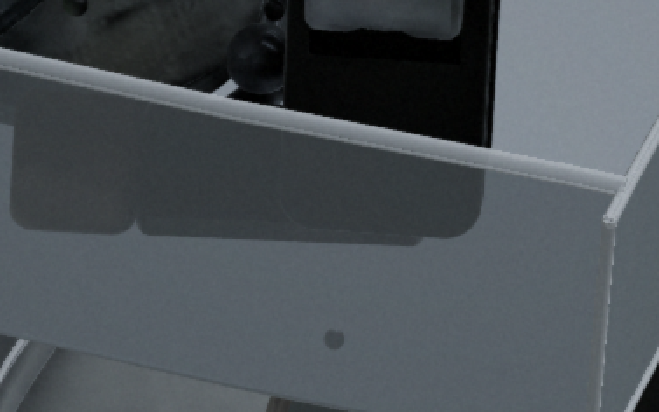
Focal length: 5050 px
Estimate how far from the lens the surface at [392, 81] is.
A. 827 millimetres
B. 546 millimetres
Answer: B
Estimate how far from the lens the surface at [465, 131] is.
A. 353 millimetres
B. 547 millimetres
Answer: B
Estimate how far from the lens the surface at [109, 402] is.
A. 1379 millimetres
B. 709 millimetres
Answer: B
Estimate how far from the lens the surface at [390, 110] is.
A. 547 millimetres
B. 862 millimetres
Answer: A
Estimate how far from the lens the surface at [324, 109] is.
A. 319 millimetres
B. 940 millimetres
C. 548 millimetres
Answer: C
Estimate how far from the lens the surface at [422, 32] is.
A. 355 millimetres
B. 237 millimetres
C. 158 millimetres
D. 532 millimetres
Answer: D
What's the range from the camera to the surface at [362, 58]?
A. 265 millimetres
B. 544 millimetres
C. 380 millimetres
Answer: B
